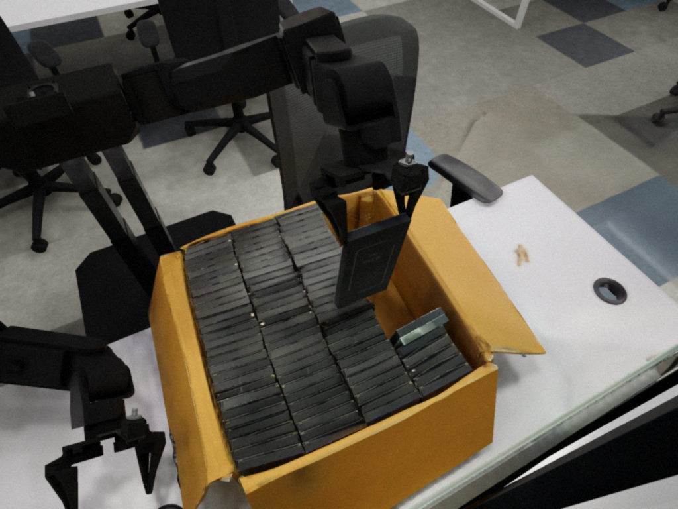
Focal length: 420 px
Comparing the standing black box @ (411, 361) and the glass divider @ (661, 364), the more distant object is the glass divider.
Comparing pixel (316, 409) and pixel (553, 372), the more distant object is pixel (553, 372).
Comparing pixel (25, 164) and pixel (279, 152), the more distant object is pixel (279, 152).
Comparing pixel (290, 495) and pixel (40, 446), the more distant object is pixel (40, 446).
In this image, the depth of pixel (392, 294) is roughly 949 millimetres.
